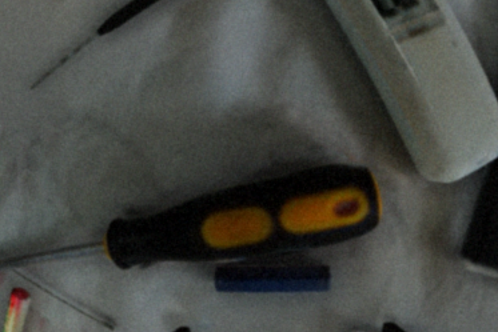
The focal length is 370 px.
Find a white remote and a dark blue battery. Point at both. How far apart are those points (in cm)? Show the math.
White remote: at (446, 103), depth ≈ 11.5 cm
Dark blue battery: at (282, 278), depth ≈ 13.1 cm
Difference across the image ≈ 8.3 cm
Depth difference = 13.1 − 11.5 = 1.6 cm
Straight-line distance = √(difference across the image² + depth difference²) = √(8.3² + 1.6²) = 8.5 cm
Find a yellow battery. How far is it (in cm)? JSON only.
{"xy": [8, 330], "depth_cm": 13.3}
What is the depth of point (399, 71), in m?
0.115
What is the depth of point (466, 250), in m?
0.133
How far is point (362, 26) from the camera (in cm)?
11.7
